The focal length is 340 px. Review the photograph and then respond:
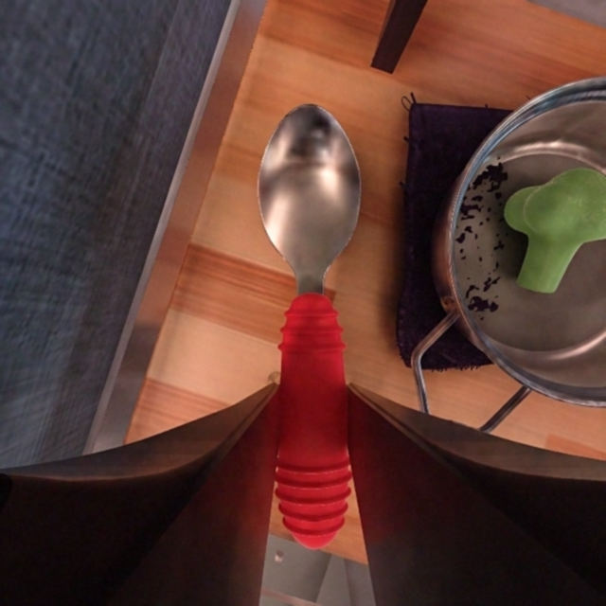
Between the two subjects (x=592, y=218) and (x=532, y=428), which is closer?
(x=592, y=218)

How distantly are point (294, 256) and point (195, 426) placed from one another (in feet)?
0.215

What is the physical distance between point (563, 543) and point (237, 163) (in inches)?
5.77

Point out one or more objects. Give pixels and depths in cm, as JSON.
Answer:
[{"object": "green vegetable", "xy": [582, 215], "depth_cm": 10.0}, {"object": "spoon", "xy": [322, 174], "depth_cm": 10.5}]

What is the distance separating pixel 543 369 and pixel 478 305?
0.033 metres

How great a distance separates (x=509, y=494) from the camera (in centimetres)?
2.7

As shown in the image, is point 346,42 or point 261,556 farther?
point 346,42

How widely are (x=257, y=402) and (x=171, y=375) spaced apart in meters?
0.088

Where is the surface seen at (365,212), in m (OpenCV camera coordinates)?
(0.026, -0.038, 0.141)

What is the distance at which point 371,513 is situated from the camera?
0.070 m

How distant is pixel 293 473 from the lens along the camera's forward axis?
0.097 metres

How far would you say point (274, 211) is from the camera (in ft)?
0.346

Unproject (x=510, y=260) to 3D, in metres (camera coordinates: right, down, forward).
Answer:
(0.080, -0.016, 0.129)

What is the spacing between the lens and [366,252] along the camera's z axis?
0.463ft

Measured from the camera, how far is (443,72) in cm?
13.9

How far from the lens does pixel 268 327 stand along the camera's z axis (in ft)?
0.466

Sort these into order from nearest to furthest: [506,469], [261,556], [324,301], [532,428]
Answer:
[506,469], [261,556], [324,301], [532,428]

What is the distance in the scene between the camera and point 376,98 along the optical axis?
139 mm
